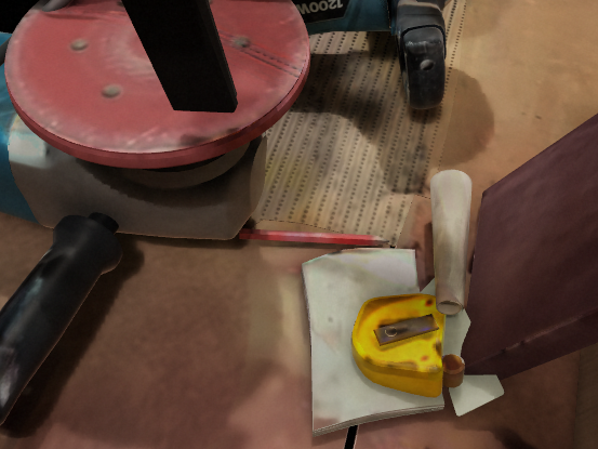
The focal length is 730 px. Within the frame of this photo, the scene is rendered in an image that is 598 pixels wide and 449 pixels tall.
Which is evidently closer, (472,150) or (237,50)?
(237,50)

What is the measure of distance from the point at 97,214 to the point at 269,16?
0.499ft

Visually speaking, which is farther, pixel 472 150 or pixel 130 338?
pixel 472 150

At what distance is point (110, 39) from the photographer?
36.2 centimetres

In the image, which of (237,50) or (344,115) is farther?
(344,115)

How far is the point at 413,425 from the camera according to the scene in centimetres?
40.8

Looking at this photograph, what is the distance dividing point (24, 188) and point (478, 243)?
0.902 feet

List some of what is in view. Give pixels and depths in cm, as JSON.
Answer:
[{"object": "red pencil", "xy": [274, 234], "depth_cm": 47.3}, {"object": "yellow tape measure", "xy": [412, 358], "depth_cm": 39.8}]

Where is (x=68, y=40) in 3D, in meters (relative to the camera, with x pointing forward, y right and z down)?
(0.362, -0.111, -0.089)

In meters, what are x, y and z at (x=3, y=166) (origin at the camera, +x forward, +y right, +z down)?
(0.407, -0.160, -0.031)

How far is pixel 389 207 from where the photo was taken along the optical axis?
1.638 ft

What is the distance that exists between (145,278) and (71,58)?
0.155m

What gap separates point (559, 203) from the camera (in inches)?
15.97

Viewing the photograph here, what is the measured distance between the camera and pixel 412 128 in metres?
0.544

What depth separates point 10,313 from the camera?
0.371m

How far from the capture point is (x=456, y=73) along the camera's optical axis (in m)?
0.581

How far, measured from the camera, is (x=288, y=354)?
0.432 m

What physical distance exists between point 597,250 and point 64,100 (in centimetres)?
26.2
